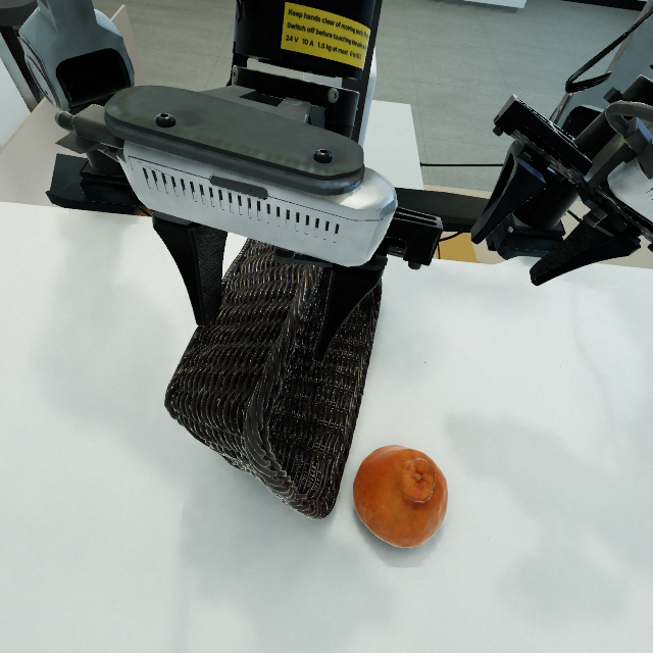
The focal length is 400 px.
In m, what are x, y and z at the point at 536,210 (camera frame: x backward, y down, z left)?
(-0.557, -0.161, -0.292)

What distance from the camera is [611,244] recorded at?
0.287 meters

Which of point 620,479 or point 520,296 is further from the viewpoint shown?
point 520,296

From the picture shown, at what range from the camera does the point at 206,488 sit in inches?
15.24

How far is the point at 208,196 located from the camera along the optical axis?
12.0 cm

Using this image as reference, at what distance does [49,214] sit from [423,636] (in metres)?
0.672

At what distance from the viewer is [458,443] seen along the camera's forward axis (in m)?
0.435

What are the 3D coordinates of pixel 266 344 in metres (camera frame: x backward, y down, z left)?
(-0.284, 0.013, 0.042)

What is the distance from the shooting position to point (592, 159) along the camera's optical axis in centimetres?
25.9

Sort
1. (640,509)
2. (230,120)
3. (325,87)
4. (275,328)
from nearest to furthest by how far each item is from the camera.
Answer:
(230,120), (325,87), (275,328), (640,509)

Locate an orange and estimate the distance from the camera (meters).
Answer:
(385, 490), 0.345 meters

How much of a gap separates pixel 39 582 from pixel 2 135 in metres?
0.737

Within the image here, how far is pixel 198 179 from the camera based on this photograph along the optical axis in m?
0.116

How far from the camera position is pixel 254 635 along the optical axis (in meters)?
0.329

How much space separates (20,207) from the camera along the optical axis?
1.857 ft

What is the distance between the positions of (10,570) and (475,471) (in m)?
0.435

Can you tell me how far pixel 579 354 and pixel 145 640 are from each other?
554 mm

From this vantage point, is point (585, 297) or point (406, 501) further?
point (585, 297)
